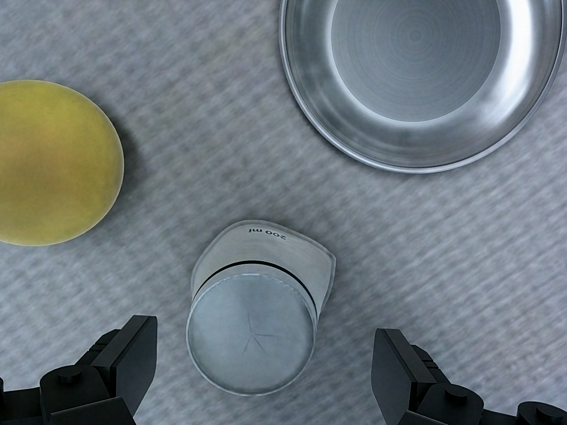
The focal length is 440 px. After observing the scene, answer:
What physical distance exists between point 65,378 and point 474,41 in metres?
0.23

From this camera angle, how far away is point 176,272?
240mm

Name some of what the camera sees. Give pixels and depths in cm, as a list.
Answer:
- white container [257,264]: 17.5 cm

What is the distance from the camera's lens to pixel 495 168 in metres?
0.23

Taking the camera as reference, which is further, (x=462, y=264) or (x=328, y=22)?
(x=462, y=264)

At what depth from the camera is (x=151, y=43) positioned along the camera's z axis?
22.3 cm

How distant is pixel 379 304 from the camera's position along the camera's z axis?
244 mm

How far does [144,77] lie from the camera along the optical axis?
0.23m

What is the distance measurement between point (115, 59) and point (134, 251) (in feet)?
0.33

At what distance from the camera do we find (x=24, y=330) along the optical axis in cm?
24.4

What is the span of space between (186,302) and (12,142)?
0.398 feet

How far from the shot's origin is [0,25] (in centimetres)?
22.1

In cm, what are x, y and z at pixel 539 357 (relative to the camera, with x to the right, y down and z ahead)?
(14.6, 8.3, 25.0)

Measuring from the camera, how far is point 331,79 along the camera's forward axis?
0.22 metres

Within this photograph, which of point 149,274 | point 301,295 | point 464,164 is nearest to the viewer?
point 301,295

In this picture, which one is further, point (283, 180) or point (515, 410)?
point (515, 410)

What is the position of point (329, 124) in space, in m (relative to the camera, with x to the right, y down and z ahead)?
(0.023, -0.045, 0.221)

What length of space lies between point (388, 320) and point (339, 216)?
0.215 feet
